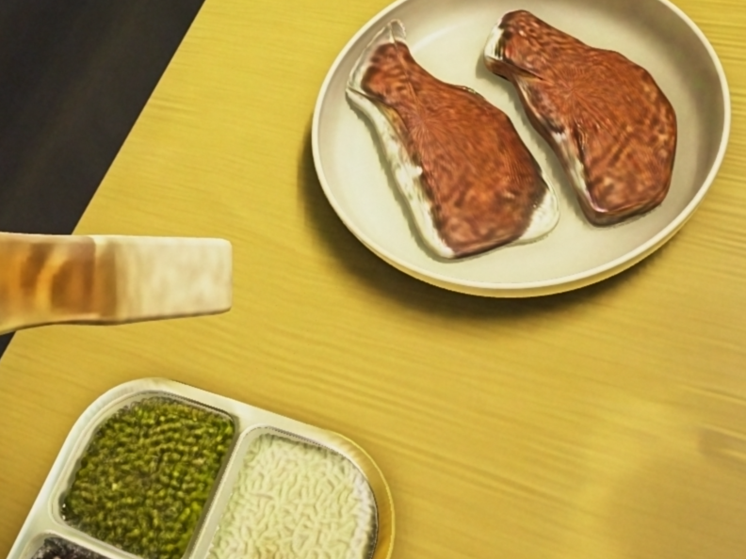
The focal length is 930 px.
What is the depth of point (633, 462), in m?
0.399
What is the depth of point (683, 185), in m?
0.456
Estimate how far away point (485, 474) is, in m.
0.413
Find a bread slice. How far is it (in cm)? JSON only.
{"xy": [146, 278], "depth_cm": 19.7}
